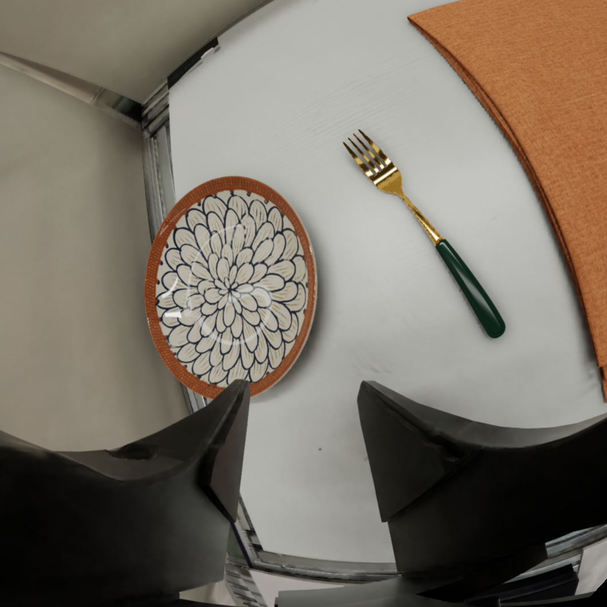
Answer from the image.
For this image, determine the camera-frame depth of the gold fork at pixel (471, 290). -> 19.1 cm
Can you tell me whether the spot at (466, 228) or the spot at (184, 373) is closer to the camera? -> the spot at (466, 228)
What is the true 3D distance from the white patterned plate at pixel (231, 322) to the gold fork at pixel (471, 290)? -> 21.0 cm
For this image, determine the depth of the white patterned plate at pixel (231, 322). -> 28.3 cm
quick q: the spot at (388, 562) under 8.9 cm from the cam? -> no
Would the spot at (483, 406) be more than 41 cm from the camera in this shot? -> no
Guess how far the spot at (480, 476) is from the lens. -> 4.4 cm
